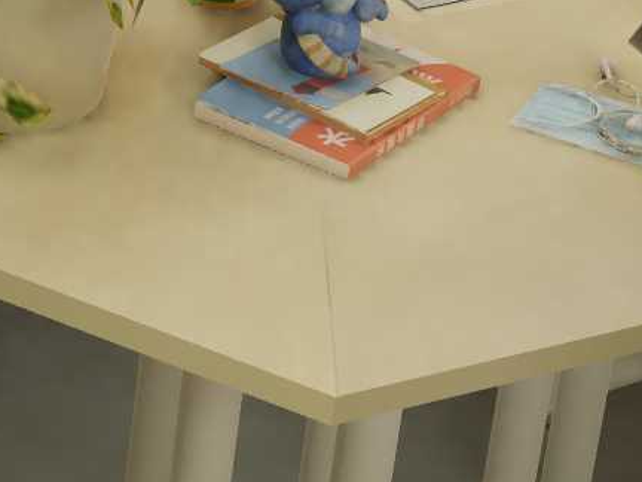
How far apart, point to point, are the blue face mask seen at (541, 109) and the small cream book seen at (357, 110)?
0.18 meters
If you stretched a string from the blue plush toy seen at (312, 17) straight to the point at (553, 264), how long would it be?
0.30 meters
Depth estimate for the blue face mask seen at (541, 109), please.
3.37 meters
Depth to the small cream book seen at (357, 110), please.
3.28 meters
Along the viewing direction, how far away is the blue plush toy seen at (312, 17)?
3.28 meters
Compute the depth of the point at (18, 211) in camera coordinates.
3.13 meters
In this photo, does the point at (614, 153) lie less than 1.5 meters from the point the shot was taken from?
no
